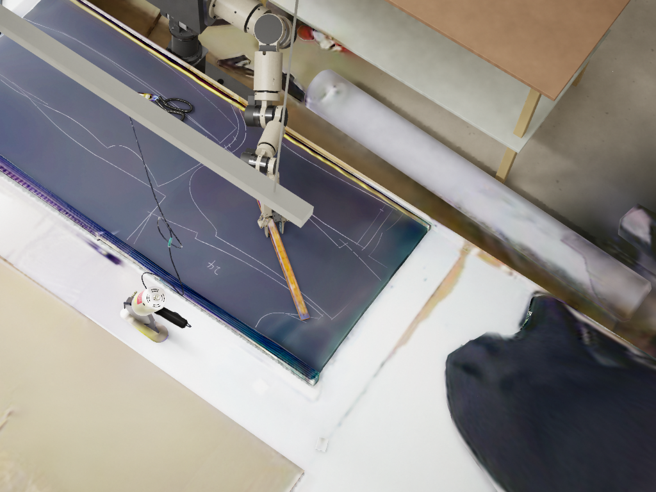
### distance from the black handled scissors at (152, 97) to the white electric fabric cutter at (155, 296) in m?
about 0.96 m

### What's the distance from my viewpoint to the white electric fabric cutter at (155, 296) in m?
about 4.03 m

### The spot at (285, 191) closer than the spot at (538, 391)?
yes

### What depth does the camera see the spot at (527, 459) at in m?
about 4.07 m

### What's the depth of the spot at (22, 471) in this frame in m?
about 3.94 m

